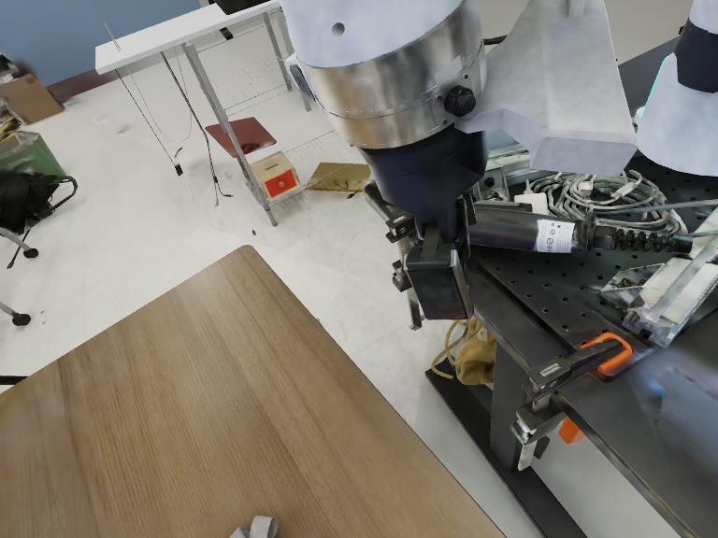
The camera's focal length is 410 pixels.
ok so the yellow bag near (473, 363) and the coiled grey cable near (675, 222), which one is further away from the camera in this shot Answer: The yellow bag
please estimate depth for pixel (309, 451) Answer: Approx. 40.7 cm
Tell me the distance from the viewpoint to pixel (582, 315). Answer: Approx. 42.7 cm
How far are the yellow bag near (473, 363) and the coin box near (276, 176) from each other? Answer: Approx. 111.2 cm
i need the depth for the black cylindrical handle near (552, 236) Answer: Approx. 44.2 cm
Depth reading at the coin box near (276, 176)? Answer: Approx. 168.1 cm
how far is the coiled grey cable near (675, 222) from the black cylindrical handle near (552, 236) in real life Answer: Approx. 15.2 cm
